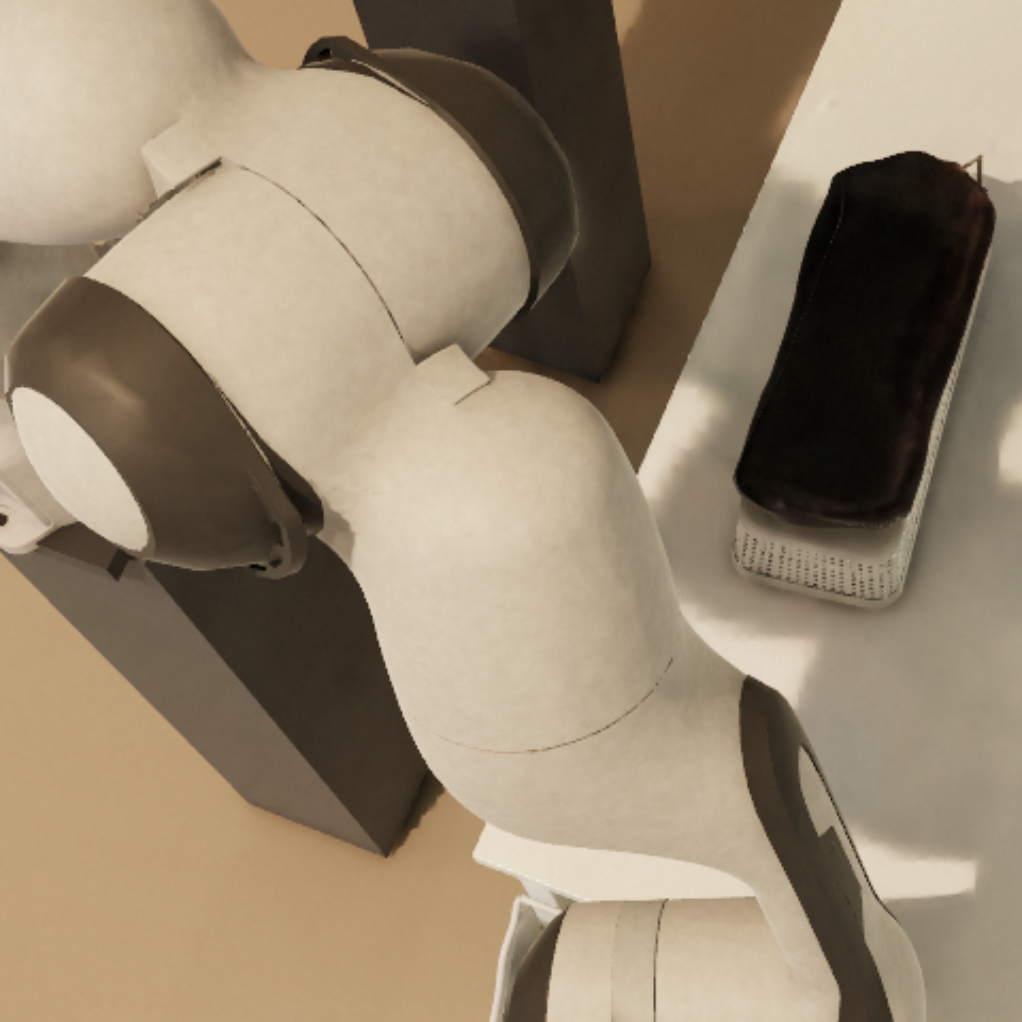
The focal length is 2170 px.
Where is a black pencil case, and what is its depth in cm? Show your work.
Location: (848, 303)
Edge pixels: (792, 310), (954, 361)
Size in the image = √((954 − 792)² + (361 − 310)²) = 170 px
Actual size ≈ 9.5 cm
Depth = focal length × actual size ÷ size in the image = 2170 × 9.5 ÷ 170 = 121.3 cm
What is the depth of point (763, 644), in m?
1.199
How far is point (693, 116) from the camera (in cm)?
221.2
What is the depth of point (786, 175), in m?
1.308
